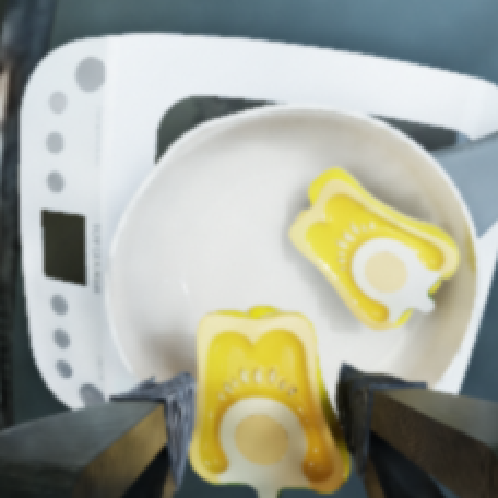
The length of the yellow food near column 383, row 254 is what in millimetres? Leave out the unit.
48
